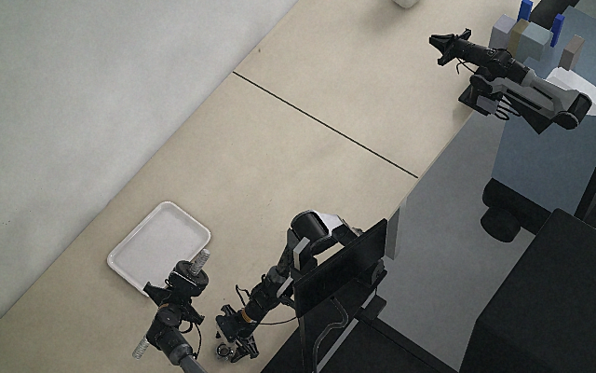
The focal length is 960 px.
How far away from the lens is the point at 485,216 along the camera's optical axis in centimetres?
350.6

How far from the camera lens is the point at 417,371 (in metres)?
2.551

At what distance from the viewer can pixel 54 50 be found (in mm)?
2260

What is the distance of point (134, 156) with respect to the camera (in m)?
2.838

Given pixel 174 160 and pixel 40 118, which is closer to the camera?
pixel 40 118

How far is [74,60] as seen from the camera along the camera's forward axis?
2347mm

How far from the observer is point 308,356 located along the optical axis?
2430mm

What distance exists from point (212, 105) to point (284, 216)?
46.1cm

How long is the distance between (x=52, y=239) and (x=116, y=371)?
16.46 inches

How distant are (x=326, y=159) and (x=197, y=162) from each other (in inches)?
15.38

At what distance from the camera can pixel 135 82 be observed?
2634 mm

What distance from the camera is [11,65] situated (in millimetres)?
2158

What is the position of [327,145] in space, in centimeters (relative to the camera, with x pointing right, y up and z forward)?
(9.0, 12.4, 292.6)

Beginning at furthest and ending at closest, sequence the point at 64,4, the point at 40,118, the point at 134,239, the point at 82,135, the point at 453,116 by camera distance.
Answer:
the point at 453,116
the point at 134,239
the point at 82,135
the point at 40,118
the point at 64,4

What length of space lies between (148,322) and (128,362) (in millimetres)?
125

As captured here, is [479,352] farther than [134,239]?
Yes

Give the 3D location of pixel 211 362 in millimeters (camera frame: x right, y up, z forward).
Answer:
(-233, -476, 2594)
